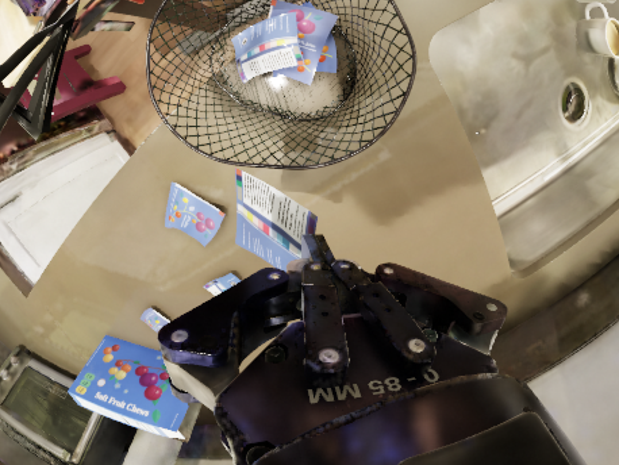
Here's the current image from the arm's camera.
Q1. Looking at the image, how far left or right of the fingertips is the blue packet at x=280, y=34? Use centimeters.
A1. 0.9 centimeters left, more or less.

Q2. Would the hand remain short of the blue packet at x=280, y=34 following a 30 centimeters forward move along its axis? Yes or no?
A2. No

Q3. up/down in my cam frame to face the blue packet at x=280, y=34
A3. Move the hand up.

